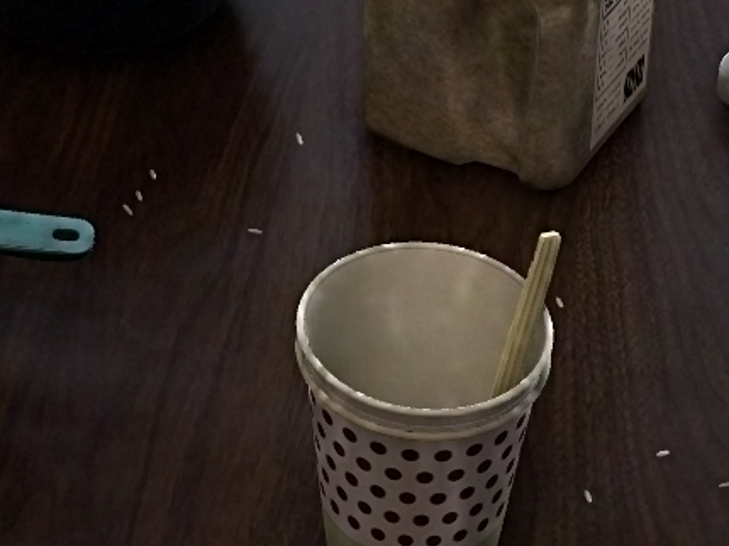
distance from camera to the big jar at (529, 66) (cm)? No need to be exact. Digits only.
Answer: 136
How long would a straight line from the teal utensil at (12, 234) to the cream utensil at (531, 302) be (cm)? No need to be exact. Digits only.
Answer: 24
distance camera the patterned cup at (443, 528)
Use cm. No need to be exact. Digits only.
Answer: 116
